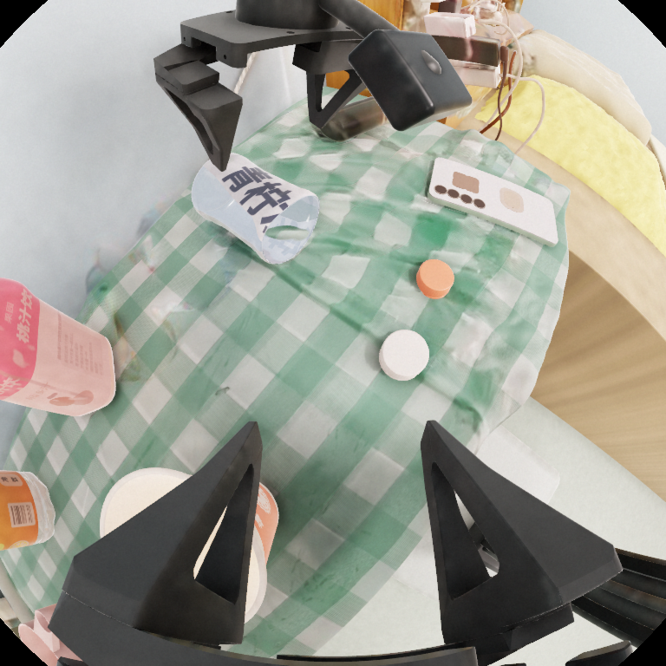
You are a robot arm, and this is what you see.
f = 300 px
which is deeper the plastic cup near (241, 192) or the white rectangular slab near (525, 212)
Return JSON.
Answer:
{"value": "white rectangular slab"}
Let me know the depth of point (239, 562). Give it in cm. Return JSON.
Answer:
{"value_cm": 7.1}
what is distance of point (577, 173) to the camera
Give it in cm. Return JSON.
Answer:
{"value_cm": 43.7}
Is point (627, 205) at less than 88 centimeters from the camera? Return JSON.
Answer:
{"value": true}
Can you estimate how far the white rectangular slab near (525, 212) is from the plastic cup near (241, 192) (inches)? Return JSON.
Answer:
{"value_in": 11.8}
